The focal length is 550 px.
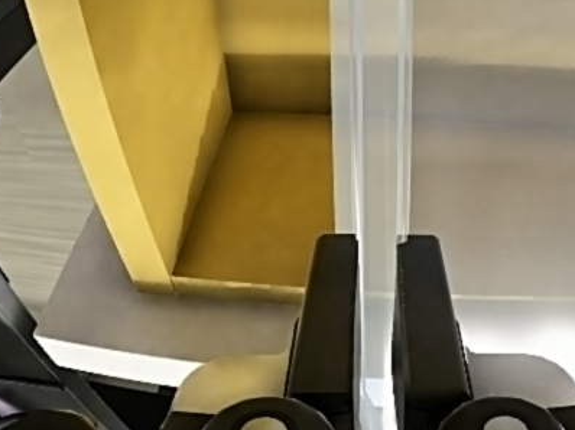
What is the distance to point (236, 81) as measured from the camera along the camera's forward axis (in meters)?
0.198

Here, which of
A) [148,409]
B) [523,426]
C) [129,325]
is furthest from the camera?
[148,409]

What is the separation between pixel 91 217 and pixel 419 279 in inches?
5.80

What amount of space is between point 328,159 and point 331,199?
1.9 cm

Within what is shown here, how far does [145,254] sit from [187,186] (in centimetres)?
2.7

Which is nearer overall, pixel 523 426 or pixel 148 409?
pixel 523 426

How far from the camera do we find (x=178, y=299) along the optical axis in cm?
16.1

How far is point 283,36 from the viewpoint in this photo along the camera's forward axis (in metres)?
0.182

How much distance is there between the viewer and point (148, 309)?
0.159m

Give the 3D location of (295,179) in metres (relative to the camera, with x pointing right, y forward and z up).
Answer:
(0.003, 0.180, 0.012)

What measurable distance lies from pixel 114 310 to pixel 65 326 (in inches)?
0.65

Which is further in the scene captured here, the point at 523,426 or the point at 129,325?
the point at 129,325

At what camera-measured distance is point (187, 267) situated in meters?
0.158

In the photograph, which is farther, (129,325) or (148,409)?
(148,409)

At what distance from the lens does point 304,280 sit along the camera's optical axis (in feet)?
0.496

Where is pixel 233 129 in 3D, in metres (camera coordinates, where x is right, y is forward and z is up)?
(-0.020, 0.201, 0.032)

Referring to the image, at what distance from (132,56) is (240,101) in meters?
0.087

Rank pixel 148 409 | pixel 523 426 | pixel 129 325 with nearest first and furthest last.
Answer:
pixel 523 426 → pixel 129 325 → pixel 148 409

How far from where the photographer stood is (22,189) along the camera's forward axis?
1426mm

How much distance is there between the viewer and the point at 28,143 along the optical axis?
1289 millimetres

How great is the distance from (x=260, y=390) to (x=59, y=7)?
82 mm

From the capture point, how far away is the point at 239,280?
15.3 cm

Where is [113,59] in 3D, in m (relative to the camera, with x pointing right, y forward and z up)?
(-0.038, 0.112, 0.033)
